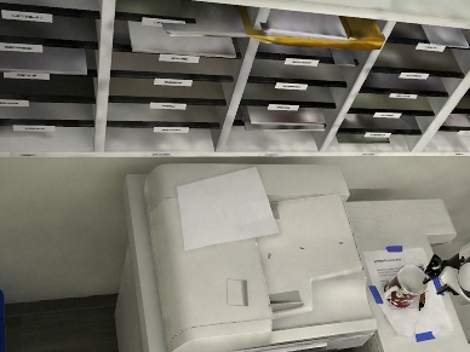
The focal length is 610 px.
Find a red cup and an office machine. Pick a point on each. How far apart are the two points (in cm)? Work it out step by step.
Red cup: at (401, 290), depth ≈ 167.3 cm
Office machine: at (305, 304), depth ≈ 150.1 cm
Difference across the image ≈ 25.9 cm
Depth difference = 167.3 - 150.1 = 17.2 cm
Straight-line distance = √(difference across the image² + depth difference²) = √(25.9² + 17.2²) = 31.1 cm
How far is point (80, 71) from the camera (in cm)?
101.3
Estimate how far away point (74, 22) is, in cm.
100.2
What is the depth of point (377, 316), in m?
1.694
